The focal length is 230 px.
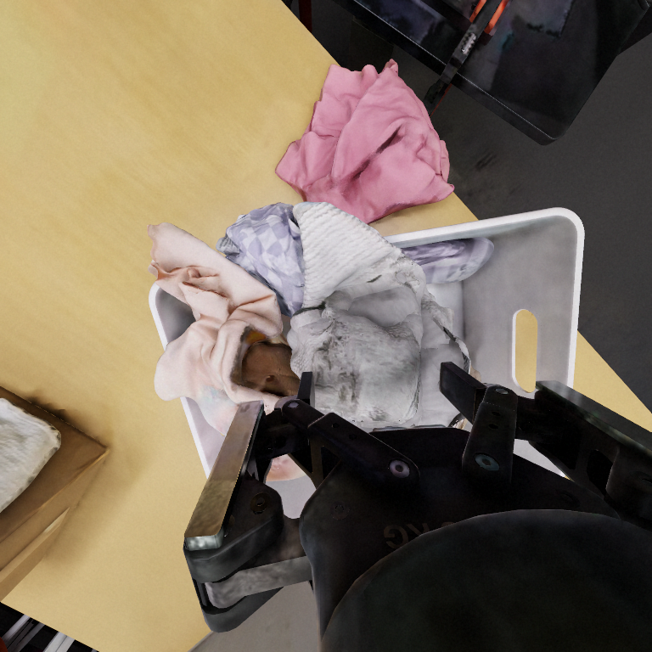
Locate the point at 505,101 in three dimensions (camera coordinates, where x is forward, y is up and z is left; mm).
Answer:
(309, 302, -242)

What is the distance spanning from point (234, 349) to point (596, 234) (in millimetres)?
1624

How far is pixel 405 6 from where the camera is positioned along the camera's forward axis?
11.29 inches

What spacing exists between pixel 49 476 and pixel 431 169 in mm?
691

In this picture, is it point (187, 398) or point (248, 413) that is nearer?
point (248, 413)

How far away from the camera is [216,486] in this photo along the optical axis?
65mm

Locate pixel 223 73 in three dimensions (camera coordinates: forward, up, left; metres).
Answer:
(0.301, 0.332, 0.134)

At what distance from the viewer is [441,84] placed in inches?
12.03

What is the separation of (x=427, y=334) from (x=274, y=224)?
152 millimetres

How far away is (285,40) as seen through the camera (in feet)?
0.962

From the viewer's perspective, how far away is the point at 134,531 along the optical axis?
478mm

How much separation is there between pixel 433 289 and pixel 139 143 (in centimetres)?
47.4

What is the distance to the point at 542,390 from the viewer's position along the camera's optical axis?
0.106 m

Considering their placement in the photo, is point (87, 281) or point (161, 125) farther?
point (87, 281)

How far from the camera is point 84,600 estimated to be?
1.723 feet

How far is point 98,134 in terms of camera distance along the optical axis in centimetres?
31.8

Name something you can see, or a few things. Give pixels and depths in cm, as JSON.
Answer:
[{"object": "pink cloth", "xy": [359, 171], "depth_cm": 27.5}]

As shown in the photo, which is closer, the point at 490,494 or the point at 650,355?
the point at 490,494
